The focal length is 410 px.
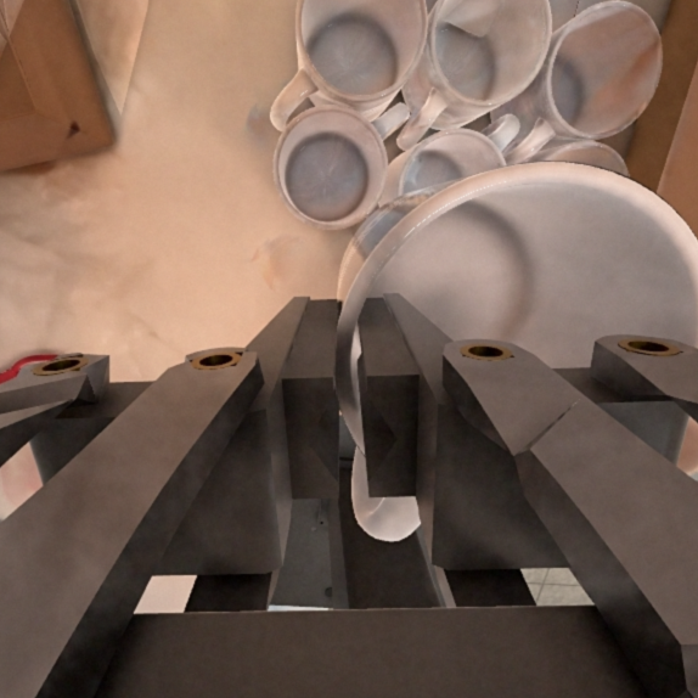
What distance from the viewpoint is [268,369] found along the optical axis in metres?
0.060

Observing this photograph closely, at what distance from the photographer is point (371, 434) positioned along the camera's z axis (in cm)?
7.4

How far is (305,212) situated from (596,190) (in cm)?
31.4

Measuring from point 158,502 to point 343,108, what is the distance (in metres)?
0.296

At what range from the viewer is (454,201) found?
0.253 ft

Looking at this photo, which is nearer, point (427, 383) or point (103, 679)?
point (103, 679)

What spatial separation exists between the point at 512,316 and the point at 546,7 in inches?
9.08

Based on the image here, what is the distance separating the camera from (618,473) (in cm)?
2.7

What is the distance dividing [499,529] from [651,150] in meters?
0.436

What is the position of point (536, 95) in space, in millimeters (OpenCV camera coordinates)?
(132, -178, 289)

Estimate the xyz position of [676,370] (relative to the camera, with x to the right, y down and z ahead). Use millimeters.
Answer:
(35, 2, 44)

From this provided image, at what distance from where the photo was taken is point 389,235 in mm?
79

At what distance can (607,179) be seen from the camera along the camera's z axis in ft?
0.250

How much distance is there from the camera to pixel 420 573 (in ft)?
2.100

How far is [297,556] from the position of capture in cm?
95.4

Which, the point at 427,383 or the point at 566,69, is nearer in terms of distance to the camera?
the point at 427,383
